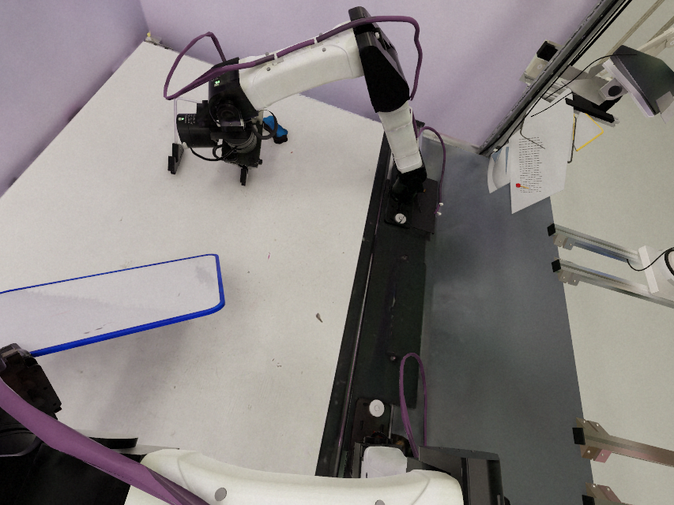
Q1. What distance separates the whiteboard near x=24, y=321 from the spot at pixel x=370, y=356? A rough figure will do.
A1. 0.52 meters

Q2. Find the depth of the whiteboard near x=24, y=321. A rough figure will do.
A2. 0.41 meters

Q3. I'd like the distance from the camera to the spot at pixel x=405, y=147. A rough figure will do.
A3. 0.66 meters

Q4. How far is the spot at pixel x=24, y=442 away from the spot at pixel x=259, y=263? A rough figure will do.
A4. 0.49 meters

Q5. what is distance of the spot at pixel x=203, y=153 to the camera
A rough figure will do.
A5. 0.80 meters

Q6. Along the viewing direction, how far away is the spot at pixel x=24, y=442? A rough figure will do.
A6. 0.23 meters

